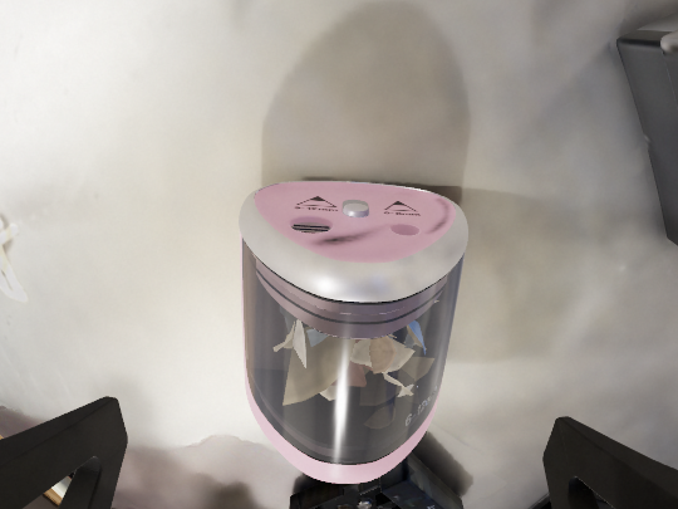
<question>For point <504, 394> and the pink pencil sharpener at <345, 244>, which is farther from the camera?</question>
<answer>point <504, 394></answer>
<question>For point <72, 493> and point <404, 62>, which is farther from the camera?</question>
<answer>point <404, 62></answer>
<question>For point <443, 415> and point <237, 158>, which is farther from the camera?</question>
<answer>point <443, 415></answer>
<question>Is distance camera to point <52, 172> smaller than 0.13 meters? (Y/N)</question>
<answer>N</answer>
<question>How far is the pink pencil sharpener at <345, 244> from point <72, 493>? No need to be exact.</question>
<answer>0.09 meters</answer>
<question>What depth does the camera see point <101, 83> at? No need to be exact.</question>
<answer>0.17 meters</answer>
